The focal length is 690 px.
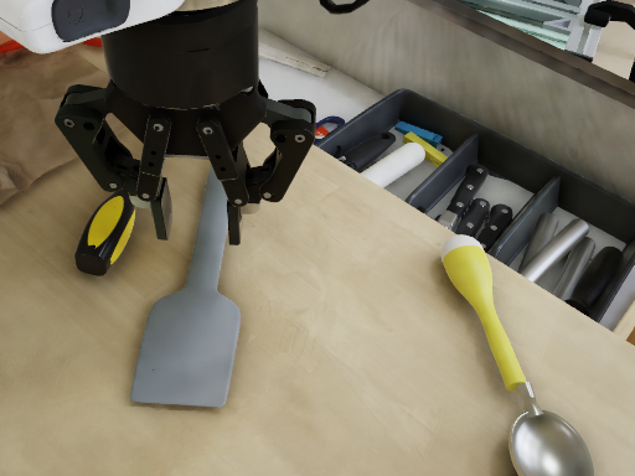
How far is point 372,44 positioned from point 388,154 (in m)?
0.157

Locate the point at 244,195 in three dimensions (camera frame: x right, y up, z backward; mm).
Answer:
(-42, 25, -400)

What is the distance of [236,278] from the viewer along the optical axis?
46.0cm

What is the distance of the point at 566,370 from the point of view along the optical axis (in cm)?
42.9

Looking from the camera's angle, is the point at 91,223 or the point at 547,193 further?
the point at 547,193

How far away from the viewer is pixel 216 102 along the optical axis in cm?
32.8

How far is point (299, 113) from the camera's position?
0.371m

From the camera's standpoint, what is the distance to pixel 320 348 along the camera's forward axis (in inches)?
16.83

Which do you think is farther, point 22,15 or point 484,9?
point 484,9

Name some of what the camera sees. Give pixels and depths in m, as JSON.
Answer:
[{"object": "kitchen utensil", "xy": [548, 260], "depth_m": 0.681}, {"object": "grey spatula", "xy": [170, 347], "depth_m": 0.413}, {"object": "yellow handled utensil", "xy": [537, 435], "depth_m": 0.391}, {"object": "blue clip", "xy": [432, 136], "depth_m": 0.838}, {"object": "long narrow strip", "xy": [313, 63], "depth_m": 0.952}, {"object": "yellow black screwdriver", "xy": [91, 249], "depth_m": 0.435}]

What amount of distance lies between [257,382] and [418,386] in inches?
3.78

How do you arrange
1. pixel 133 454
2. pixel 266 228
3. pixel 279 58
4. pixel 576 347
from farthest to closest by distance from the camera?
pixel 279 58 > pixel 266 228 > pixel 576 347 > pixel 133 454

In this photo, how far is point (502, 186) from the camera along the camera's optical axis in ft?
2.639

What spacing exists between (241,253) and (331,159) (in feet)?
0.391

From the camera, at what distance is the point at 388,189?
79.0 cm

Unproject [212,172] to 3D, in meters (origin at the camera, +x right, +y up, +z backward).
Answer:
(-0.077, 0.048, -0.512)

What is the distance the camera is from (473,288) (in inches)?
17.43

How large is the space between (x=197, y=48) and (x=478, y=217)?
50.9cm
